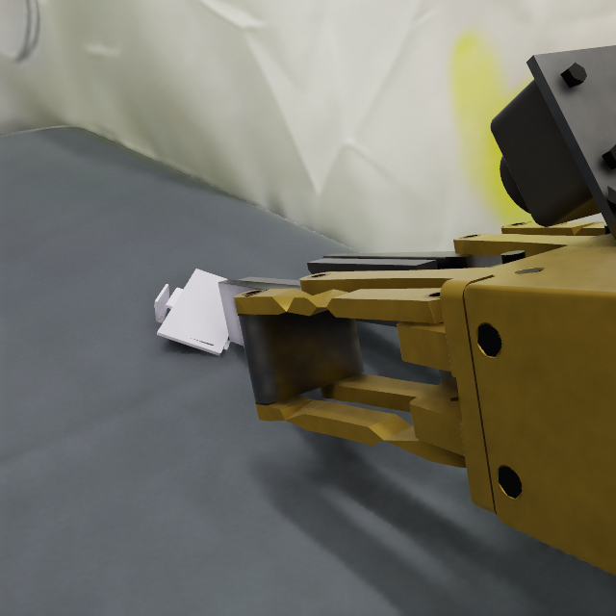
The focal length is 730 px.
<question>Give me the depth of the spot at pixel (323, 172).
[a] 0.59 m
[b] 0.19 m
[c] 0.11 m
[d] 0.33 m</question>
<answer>d</answer>
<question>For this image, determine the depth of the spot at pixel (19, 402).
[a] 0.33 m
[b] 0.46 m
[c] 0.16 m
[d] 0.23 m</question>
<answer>d</answer>
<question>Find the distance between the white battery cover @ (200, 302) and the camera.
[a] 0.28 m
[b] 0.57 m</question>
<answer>a</answer>
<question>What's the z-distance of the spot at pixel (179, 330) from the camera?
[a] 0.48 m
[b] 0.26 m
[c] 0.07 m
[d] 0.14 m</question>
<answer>b</answer>
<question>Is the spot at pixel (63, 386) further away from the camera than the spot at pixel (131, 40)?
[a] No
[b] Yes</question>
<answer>a</answer>
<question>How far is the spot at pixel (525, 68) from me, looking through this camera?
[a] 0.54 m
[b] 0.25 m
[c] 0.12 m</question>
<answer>b</answer>
